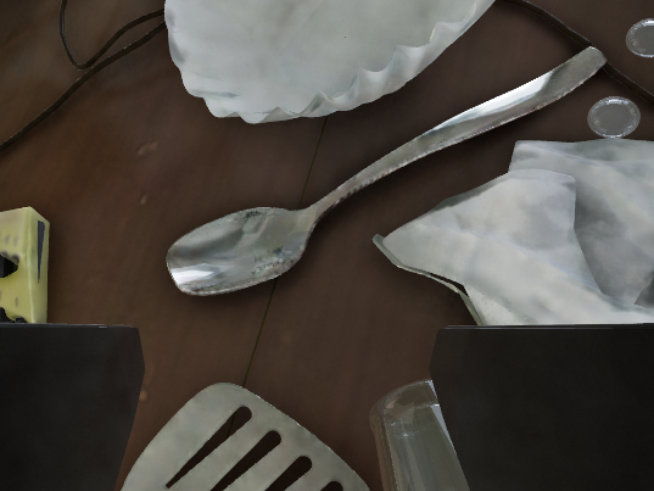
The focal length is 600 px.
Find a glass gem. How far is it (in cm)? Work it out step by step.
Position in the image: (616, 113)
Edges: (598, 101), (629, 133)
Size in pixels = sqrt((629 - 598)^2 + (133 - 101)^2) = 45 px
Actual size: about 1.8 cm
Distance = focal length * actual size / size in pixels = 600 * 1.8 / 45 = 24.0 cm
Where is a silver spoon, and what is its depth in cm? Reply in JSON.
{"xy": [206, 252], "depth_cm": 26.4}
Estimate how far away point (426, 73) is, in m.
0.284
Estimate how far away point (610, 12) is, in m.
0.271
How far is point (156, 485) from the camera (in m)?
0.215
